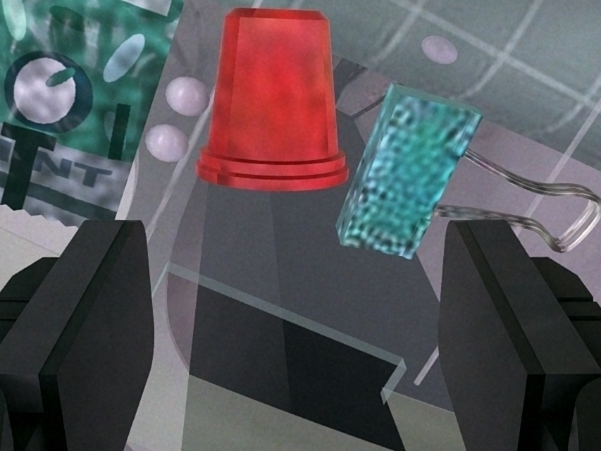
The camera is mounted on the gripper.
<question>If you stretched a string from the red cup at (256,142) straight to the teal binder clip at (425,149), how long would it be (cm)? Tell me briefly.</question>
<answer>4.0 cm or so.</answer>
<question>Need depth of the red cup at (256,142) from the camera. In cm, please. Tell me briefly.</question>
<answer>Close to 14.3 cm.</answer>
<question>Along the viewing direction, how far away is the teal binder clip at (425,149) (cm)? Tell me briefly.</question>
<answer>About 16.4 cm from the camera.</answer>
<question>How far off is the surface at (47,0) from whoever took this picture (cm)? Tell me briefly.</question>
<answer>It's 14.9 cm away.</answer>
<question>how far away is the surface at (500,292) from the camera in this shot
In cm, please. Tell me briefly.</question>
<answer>That's 8.2 cm.</answer>
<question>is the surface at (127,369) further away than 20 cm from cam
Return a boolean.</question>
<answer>false</answer>
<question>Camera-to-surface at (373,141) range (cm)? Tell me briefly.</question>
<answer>Looks like 16.6 cm.</answer>
